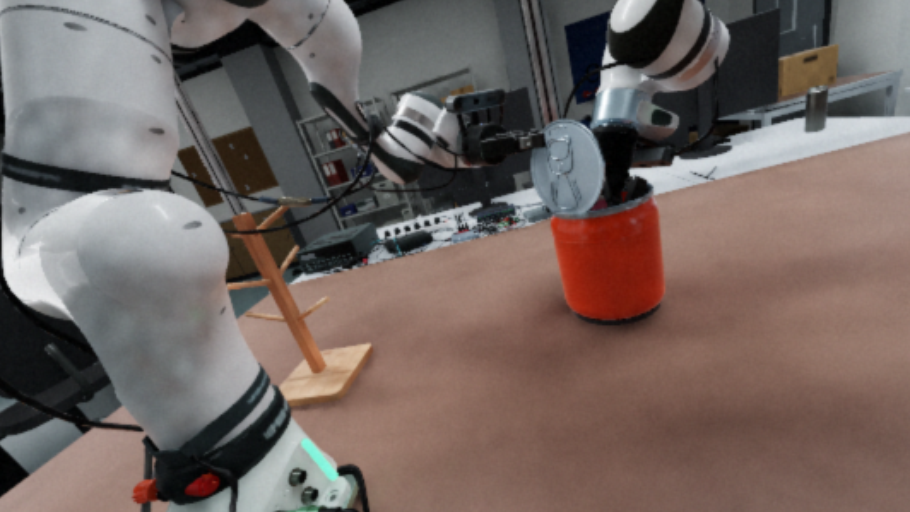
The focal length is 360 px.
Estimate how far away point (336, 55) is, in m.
0.54
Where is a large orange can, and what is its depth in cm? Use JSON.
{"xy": [616, 259], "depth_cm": 56.4}
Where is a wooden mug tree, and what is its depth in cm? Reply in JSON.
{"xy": [337, 367], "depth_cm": 72.1}
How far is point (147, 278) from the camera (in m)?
0.26
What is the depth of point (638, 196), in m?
0.56
